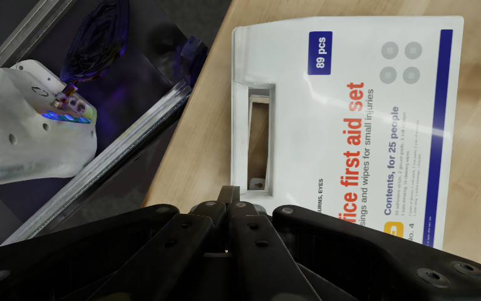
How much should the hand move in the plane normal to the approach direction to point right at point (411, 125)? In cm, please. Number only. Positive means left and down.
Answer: -16, -5
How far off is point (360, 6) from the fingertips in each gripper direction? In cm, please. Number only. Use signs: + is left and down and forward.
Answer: -14, -19, 12
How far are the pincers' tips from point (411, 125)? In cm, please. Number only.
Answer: 18
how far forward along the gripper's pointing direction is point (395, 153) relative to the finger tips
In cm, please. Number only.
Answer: 6
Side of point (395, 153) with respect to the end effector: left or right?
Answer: right
